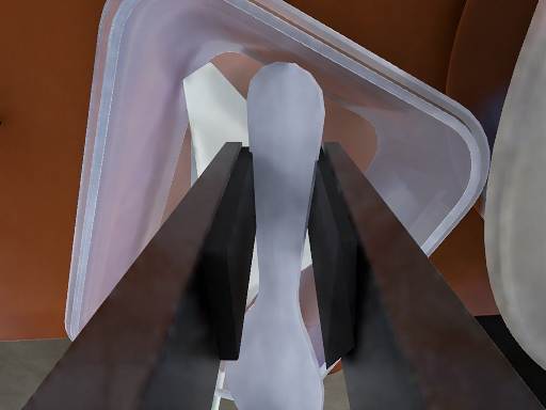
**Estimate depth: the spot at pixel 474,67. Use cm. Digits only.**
10.2

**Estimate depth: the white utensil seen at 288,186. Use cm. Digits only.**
6.8

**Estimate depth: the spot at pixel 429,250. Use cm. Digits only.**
11.4

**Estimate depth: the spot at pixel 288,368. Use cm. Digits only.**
12.8

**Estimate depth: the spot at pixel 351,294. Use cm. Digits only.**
3.6

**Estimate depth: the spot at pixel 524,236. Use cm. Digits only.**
7.0

